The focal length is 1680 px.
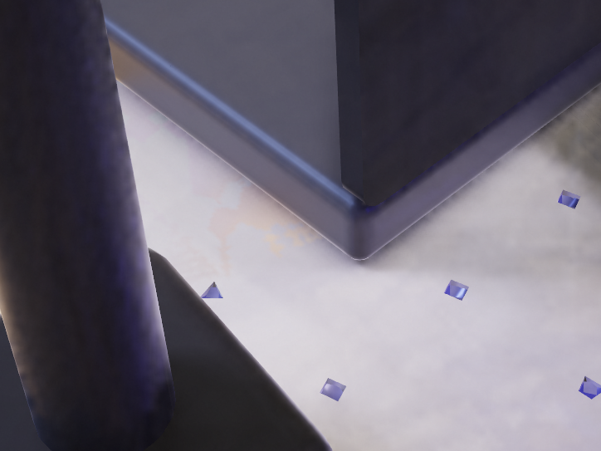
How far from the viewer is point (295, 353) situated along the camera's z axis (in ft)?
1.24

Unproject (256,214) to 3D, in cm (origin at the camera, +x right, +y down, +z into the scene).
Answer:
(-1.1, -0.3, 40.6)

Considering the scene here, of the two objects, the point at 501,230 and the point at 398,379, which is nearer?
the point at 398,379

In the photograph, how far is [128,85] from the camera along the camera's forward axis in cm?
43.1

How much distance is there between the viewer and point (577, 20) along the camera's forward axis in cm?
39.6

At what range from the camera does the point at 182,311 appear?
0.32 meters

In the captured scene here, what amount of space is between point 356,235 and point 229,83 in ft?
0.17

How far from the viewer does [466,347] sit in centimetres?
37.6

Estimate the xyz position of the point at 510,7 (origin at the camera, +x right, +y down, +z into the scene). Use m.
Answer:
(0.046, -0.048, 0.371)

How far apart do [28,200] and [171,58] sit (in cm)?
17.4

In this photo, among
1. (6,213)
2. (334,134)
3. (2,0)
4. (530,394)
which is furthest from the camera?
(334,134)

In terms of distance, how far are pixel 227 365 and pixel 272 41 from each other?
0.429 feet

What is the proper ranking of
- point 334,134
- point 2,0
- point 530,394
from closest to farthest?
point 2,0 → point 530,394 → point 334,134

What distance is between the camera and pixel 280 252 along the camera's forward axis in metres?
0.40

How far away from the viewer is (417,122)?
14.55 inches

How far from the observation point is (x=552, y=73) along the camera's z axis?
40.1cm

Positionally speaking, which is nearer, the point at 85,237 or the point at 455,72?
the point at 85,237

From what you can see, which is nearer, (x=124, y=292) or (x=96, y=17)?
(x=96, y=17)

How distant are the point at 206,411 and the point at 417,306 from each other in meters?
0.10

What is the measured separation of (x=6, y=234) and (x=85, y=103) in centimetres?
2.8

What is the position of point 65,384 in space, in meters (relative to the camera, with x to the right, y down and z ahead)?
(-0.039, 0.026, 0.277)

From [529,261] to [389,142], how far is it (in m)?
0.05

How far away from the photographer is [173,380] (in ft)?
1.00
